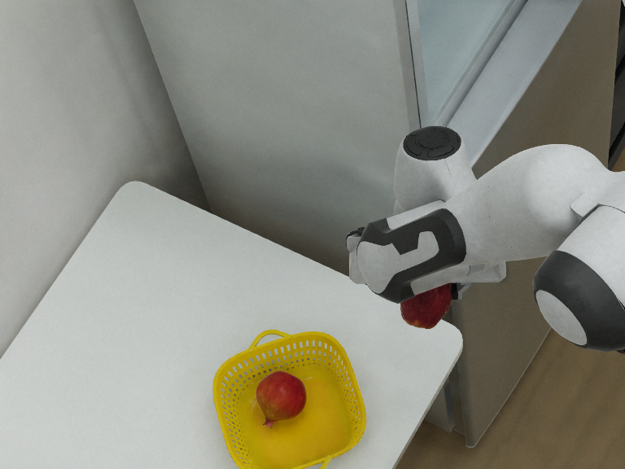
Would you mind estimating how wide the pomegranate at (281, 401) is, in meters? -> 0.07 metres
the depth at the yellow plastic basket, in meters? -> 2.34 metres
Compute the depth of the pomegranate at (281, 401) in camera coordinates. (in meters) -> 2.29 metres
